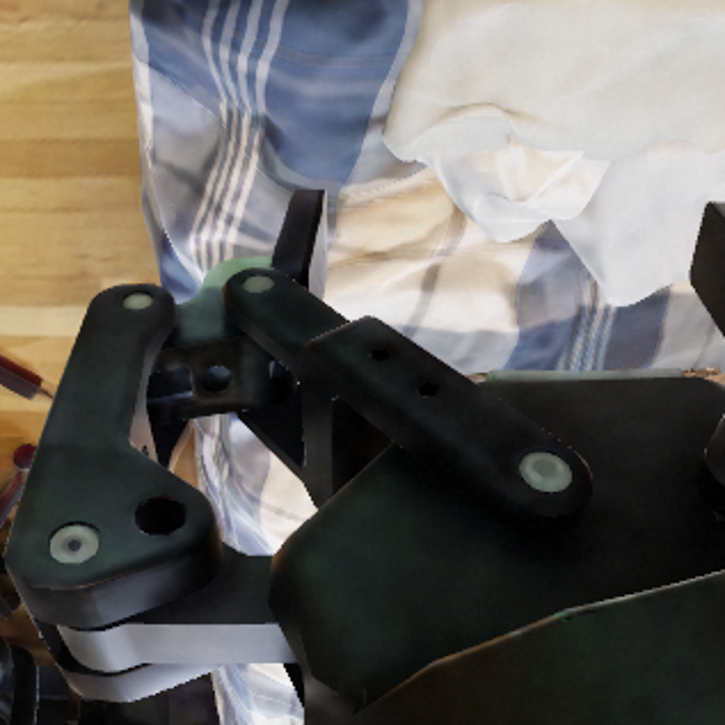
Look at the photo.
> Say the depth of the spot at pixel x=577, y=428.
3.7 inches.
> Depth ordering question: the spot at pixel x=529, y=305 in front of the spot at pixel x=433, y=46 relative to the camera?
no
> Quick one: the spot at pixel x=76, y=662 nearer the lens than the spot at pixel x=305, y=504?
yes
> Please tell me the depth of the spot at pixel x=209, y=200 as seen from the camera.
It's about 17.8 inches away.
